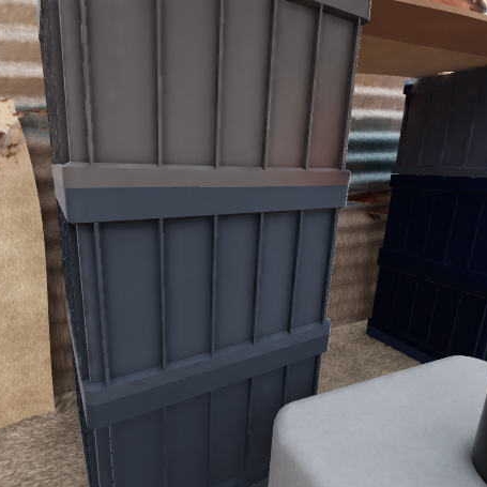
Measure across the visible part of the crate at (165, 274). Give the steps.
Actual size ≈ 27.6 cm
Opposite edges: (196, 374), (201, 187)
Size in the image = √((201 - 196)² + (374 - 187)²) = 187 px
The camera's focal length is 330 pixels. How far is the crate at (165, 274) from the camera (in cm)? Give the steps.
Depth = focal length × actual size / size in the image = 330 × 27.6 / 187 = 48.7 cm
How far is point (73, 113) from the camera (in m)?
0.353
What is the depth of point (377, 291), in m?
1.250
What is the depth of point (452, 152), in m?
0.973
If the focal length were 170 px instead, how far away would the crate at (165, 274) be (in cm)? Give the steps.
Depth = focal length × actual size / size in the image = 170 × 27.6 / 187 = 25.1 cm
